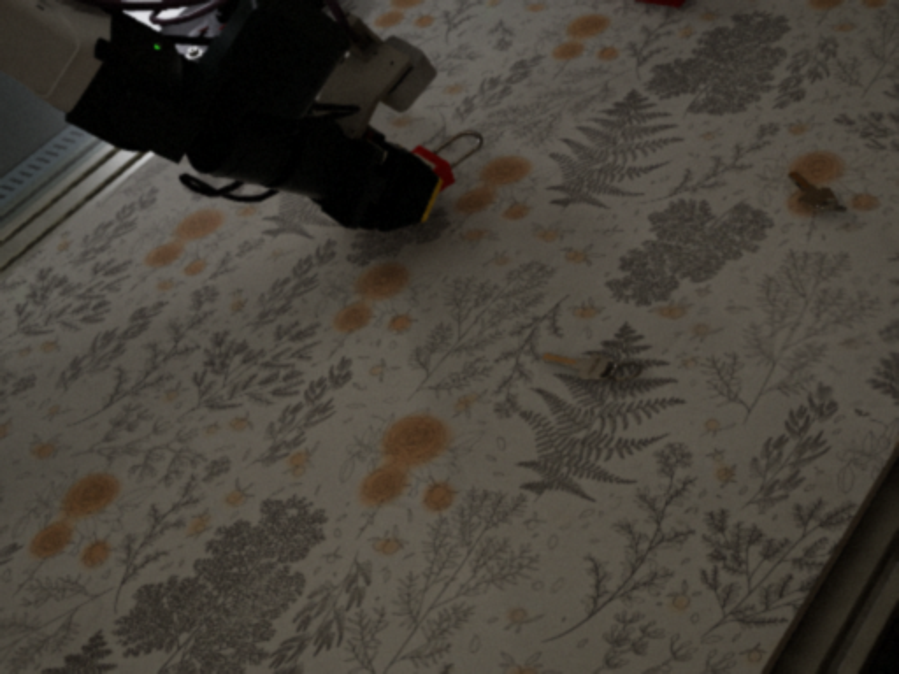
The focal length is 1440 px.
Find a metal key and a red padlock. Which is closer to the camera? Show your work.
Metal key: pixel (596, 369), depth ~ 94.0 cm
Red padlock: pixel (431, 157), depth ~ 109.9 cm
Depths: 94.0 < 109.9
Closer to the camera: metal key
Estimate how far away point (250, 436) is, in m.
0.969
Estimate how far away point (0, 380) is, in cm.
107.5
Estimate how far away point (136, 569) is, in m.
0.899
